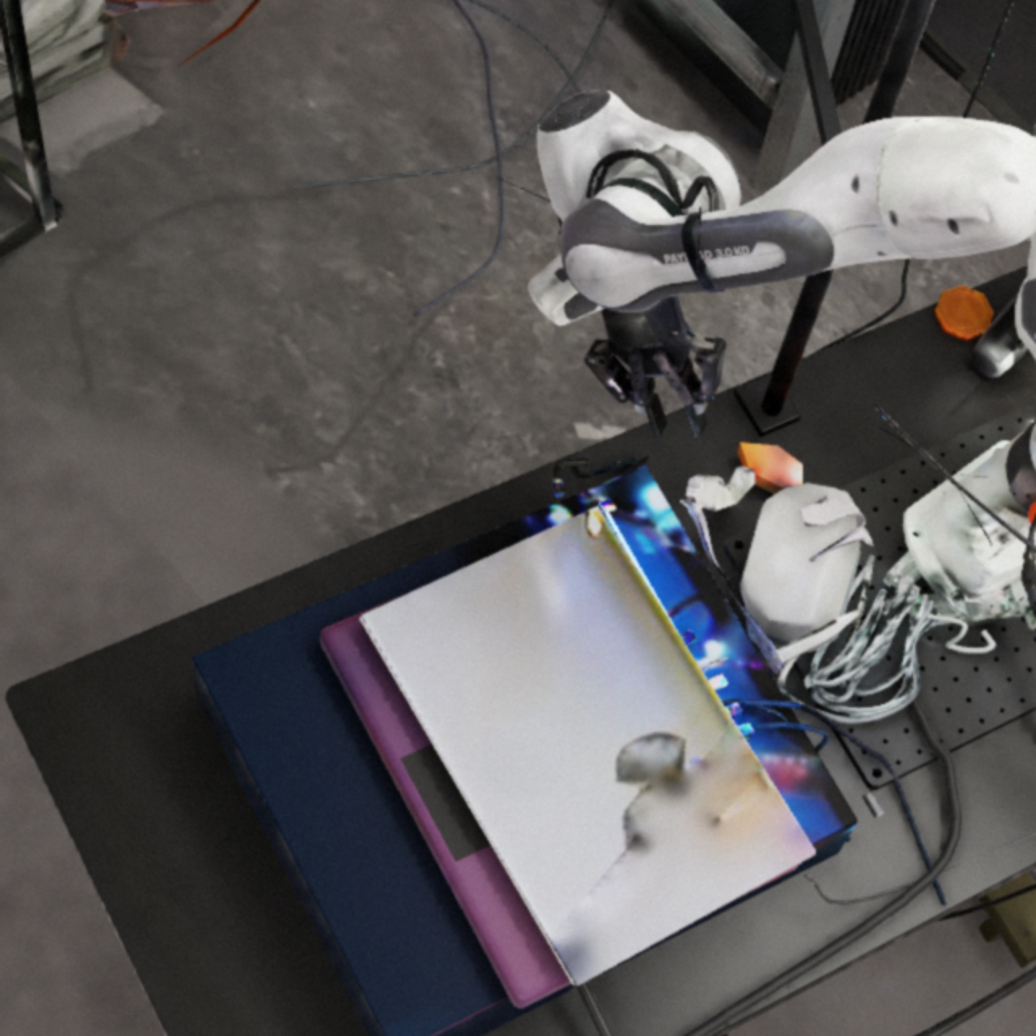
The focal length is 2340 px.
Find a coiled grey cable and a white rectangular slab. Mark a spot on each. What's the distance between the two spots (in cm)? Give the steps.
Coiled grey cable: at (910, 679), depth ≈ 234.6 cm
White rectangular slab: at (583, 669), depth ≈ 216.7 cm
Offset in the image plane ≈ 31.0 cm
Depth offset = 234.6 - 216.7 = 17.9 cm
Distance = √(offset in the image plane² + depth offset²) = √(31.0² + 17.9²) = 35.8 cm
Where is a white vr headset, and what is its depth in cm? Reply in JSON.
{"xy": [811, 538], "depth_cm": 231.3}
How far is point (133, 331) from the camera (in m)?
3.326
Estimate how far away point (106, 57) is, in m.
3.489
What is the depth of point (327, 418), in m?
3.326
